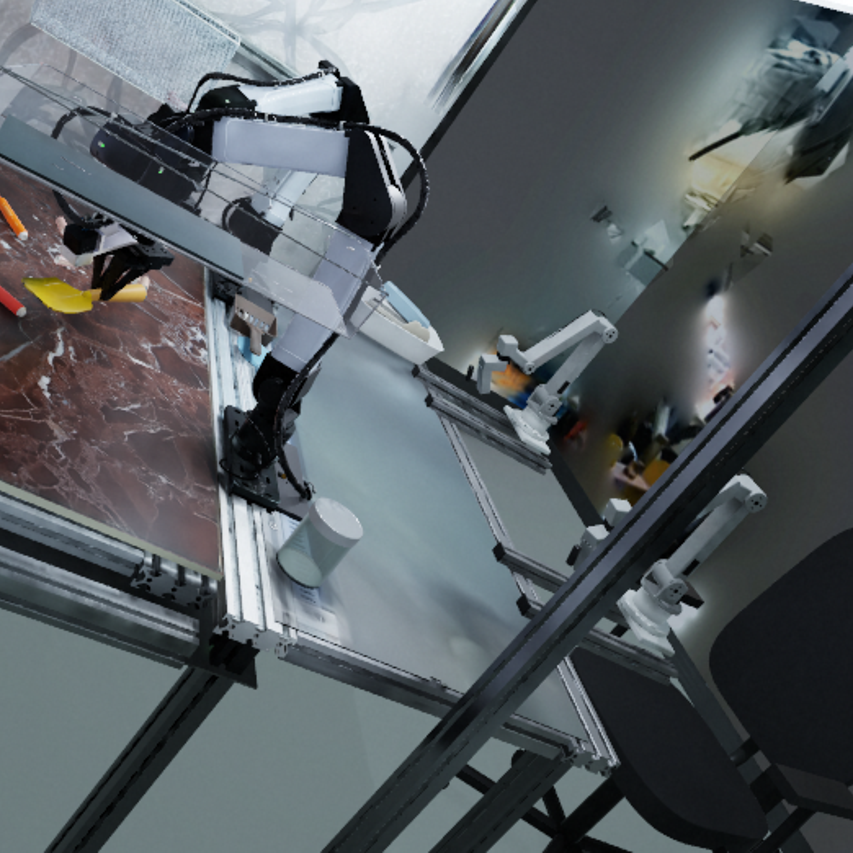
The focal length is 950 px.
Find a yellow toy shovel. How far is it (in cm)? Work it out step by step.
Pixel: (80, 301)
Opposite edges: (24, 285), (91, 304)
Apparent size = sqrt((91 - 24)**2 + (304 - 285)**2) = 70 px
Actual size ~ 9.3 cm
Distance = focal length * actual size / apparent size = 950 * 9.3 / 70 = 126.2 cm
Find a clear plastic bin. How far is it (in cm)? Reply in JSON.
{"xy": [306, 278], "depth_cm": 82.8}
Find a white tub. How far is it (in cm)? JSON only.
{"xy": [383, 330], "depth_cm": 209.4}
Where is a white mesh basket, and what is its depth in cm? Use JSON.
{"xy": [159, 90], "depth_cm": 188.0}
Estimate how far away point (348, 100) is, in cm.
162.9
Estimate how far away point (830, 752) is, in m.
2.049
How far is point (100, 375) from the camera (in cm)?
124.2
